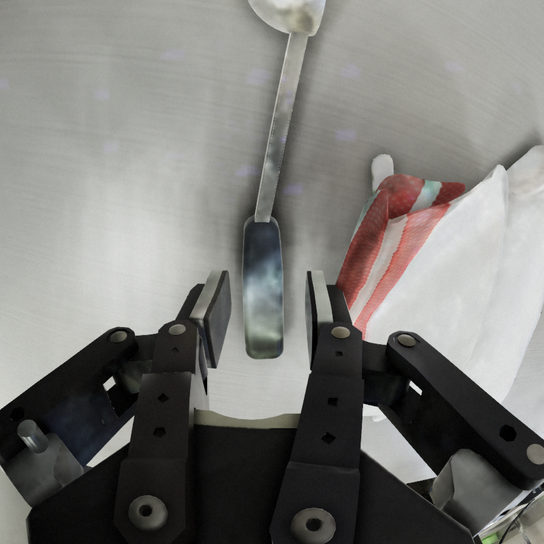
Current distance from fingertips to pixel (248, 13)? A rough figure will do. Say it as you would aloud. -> five inches
